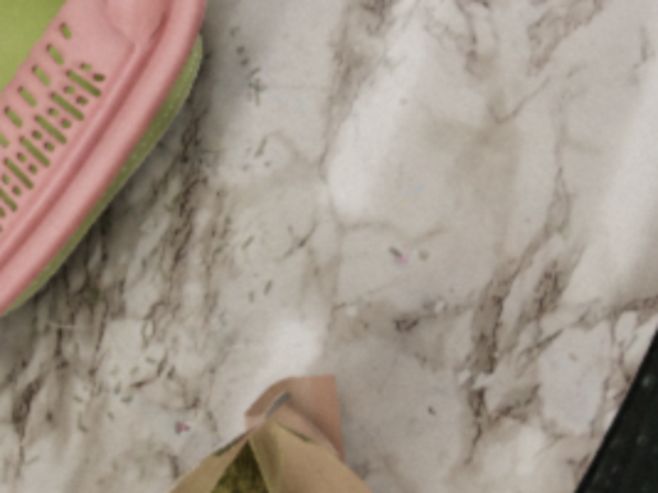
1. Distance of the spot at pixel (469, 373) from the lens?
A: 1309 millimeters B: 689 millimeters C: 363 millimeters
C
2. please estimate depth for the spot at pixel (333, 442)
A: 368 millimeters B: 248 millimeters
A
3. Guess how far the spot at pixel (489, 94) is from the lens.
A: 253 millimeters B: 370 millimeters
B
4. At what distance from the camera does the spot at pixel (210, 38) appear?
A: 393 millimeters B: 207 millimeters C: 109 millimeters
A
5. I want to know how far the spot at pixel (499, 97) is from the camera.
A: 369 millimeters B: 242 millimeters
A
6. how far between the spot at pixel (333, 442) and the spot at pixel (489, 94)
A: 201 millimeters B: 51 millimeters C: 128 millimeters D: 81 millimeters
A
